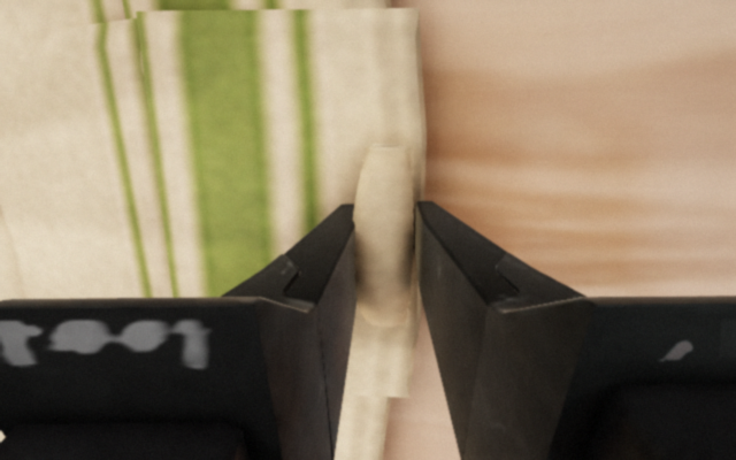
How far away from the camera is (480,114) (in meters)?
0.119

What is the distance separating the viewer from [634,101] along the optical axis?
4.42 inches

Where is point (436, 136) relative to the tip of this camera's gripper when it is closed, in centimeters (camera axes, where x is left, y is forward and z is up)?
(-1.4, 1.0, 2.3)

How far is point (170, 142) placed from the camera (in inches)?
4.32

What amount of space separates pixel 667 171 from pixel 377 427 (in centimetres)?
10.6

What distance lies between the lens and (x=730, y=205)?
11.5cm

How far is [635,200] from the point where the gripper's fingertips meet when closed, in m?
0.067

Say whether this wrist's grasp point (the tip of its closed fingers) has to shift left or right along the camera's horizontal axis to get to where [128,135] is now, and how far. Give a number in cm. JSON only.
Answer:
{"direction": "left", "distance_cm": 6.7}

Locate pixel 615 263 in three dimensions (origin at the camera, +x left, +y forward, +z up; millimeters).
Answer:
(-69, 124, -9)

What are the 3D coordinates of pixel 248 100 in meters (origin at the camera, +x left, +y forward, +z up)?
(0.028, 0.105, 0.030)

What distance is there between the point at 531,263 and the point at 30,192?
5.97 inches

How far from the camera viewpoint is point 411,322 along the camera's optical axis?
0.116m

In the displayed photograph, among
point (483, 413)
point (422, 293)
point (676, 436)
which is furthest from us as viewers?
point (422, 293)

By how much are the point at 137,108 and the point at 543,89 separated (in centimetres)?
10.4

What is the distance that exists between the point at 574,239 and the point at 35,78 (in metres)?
0.155

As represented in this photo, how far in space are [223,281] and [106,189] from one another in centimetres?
4.4

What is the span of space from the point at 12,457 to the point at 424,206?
8.1 centimetres

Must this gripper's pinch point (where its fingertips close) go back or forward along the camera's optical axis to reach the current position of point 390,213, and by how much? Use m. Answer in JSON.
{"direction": "back", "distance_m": 0.021}

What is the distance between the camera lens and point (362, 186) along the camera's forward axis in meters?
0.095

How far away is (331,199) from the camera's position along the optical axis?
0.360 feet

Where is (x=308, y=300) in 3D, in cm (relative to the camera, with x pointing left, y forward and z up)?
(0.8, 6.4, -1.0)

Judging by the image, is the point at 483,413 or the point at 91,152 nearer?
the point at 483,413

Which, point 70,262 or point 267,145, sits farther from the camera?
point 70,262

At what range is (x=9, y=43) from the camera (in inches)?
4.87

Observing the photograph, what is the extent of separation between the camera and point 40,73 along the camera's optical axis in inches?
4.81

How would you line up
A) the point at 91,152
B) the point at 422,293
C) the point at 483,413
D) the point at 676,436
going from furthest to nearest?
1. the point at 91,152
2. the point at 422,293
3. the point at 483,413
4. the point at 676,436

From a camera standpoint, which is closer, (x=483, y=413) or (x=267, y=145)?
(x=483, y=413)
